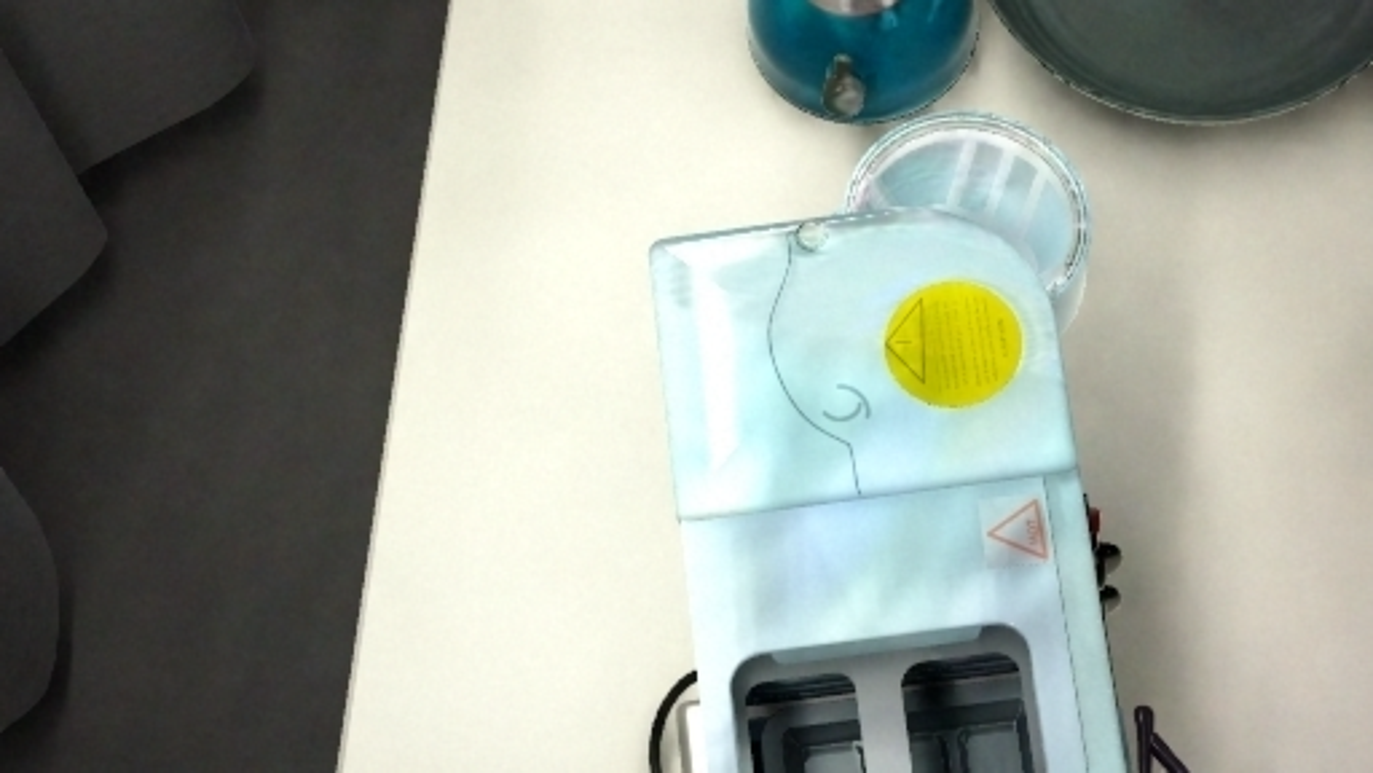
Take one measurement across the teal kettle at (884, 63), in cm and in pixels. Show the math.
Actual span: about 11.2 cm
Endpoints: (756, 63), (968, 63)
Span in pixels = 968 - 756 = 212 px
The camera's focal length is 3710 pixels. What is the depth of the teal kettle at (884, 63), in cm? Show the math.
Distance = focal length * actual span / span in pixels = 3710 * 11.2 / 212 = 196.0 cm
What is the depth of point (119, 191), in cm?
286.4
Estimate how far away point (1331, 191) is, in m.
1.924
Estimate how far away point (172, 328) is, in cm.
281.3
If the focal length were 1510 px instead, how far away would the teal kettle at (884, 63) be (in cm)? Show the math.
Distance = focal length * actual span / span in pixels = 1510 * 11.2 / 212 = 79.8 cm
